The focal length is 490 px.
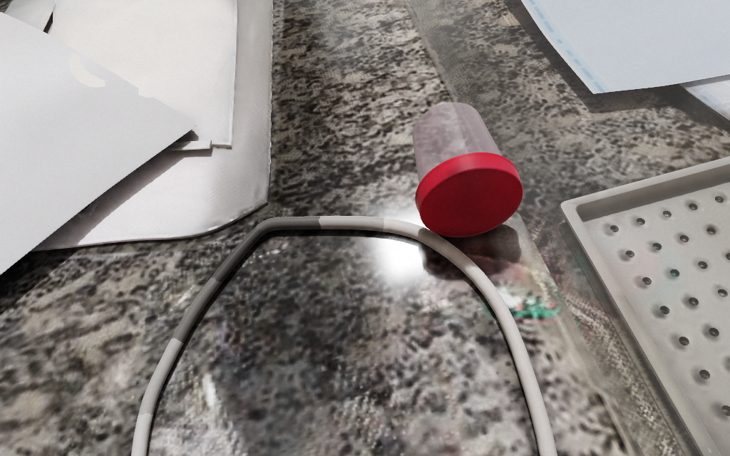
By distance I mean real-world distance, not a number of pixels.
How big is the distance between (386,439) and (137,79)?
0.28 m

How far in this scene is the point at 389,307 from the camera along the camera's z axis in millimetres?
254

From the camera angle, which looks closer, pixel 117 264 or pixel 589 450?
pixel 589 450

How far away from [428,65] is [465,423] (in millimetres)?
236

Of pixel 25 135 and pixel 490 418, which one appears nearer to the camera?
pixel 490 418

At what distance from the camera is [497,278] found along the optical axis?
256 millimetres

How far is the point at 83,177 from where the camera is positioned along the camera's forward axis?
11.76 inches

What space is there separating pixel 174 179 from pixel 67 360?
0.12 metres

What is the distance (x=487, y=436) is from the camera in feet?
0.71

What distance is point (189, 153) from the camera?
1.037ft

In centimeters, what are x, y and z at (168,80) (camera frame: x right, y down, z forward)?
(-13.4, -10.0, 33.7)

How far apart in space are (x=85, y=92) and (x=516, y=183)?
292mm

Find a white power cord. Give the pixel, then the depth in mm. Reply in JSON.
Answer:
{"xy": [535, 395], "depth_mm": 217}

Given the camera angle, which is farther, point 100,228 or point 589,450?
point 100,228

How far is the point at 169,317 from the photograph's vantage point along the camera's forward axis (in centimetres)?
26.4

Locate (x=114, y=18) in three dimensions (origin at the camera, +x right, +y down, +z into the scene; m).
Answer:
(-0.194, -0.162, 0.383)

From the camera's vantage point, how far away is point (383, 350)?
0.794 ft

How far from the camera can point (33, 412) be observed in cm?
24.4
